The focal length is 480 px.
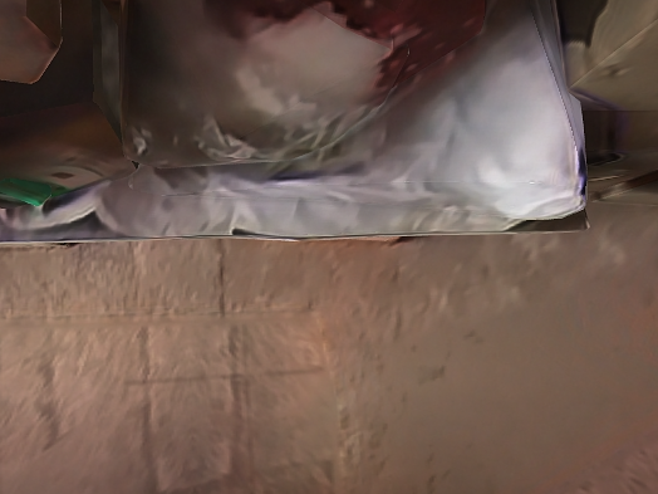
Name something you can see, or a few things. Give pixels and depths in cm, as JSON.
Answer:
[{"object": "clear plastic bag", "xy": [214, 29], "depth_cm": 32.8}]

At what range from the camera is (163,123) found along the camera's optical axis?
1.242ft

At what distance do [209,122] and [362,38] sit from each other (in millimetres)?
131

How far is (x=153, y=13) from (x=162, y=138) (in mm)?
104

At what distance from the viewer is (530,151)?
0.426m

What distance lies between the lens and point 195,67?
34.2 cm

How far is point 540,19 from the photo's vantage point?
15.83 inches

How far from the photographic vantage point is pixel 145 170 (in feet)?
1.465

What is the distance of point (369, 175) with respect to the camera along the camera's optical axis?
1.456 ft

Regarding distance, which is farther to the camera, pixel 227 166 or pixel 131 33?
pixel 227 166

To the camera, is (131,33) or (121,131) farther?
(121,131)

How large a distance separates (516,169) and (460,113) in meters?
0.069

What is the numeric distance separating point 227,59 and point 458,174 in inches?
8.77

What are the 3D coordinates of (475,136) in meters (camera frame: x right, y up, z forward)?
(0.127, 0.097, 0.427)

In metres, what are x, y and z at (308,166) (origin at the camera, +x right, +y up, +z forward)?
(-0.019, 0.074, 0.442)

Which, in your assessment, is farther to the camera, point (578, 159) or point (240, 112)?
point (578, 159)

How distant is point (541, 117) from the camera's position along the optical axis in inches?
16.44

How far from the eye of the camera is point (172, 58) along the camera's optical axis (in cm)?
33.7
